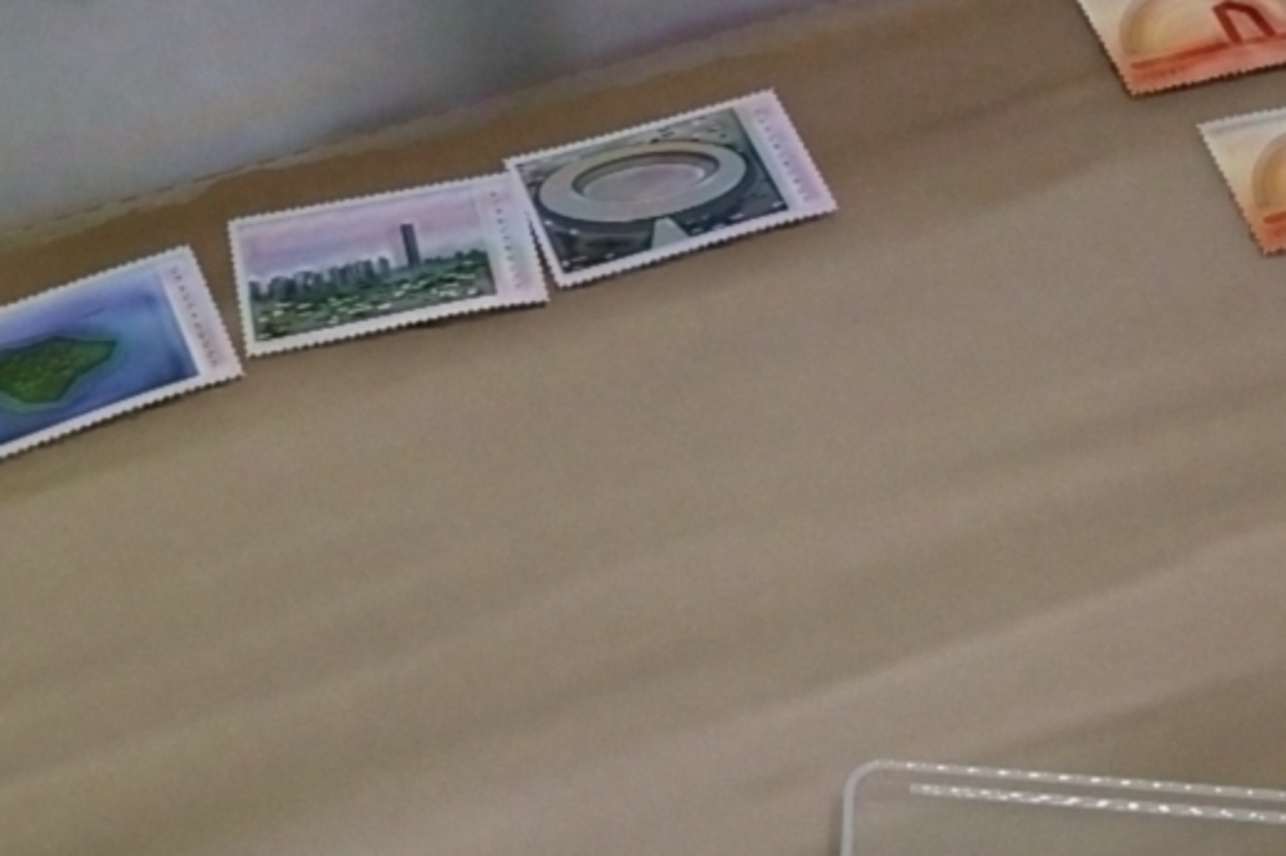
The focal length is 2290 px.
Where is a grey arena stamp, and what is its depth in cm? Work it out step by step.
Pixel: (655, 212)
Edge pixels: (532, 223), (803, 146)
Span in pixels = √((803 − 532)² + (223 − 146)²) = 282 px
Physical span ≈ 5.0 cm
Depth = focal length × physical span ÷ span in pixels = 2290 × 5.0 ÷ 282 = 40.6 cm
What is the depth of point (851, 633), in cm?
34.2
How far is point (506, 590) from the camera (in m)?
0.348
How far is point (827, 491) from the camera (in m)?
0.358
